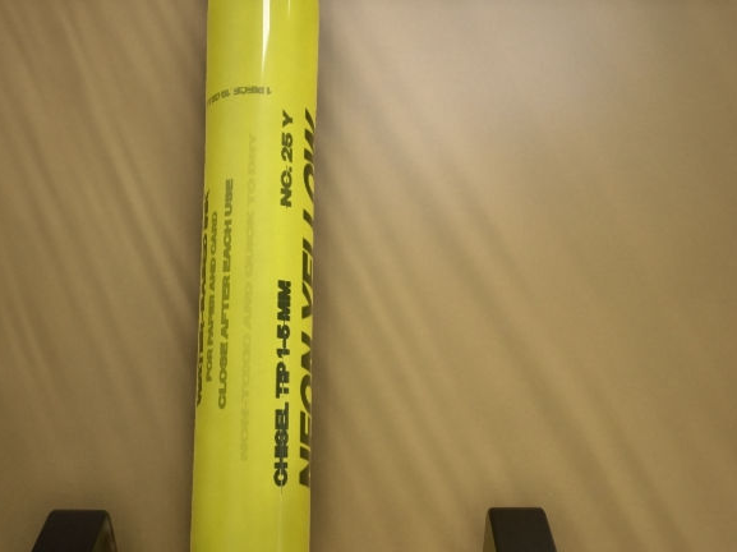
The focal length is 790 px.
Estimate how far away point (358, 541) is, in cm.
12.3
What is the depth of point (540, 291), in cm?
13.1
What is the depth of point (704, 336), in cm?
13.1
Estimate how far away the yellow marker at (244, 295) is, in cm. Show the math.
Real size ≈ 1.6 cm
Endpoints: (200, 295), (312, 297)
Size in the image = √((312 - 200)² + (297 - 295)²) = 112 px
Depth = focal length × real size / size in the image = 790 × 1.6 / 112 = 11.3 cm
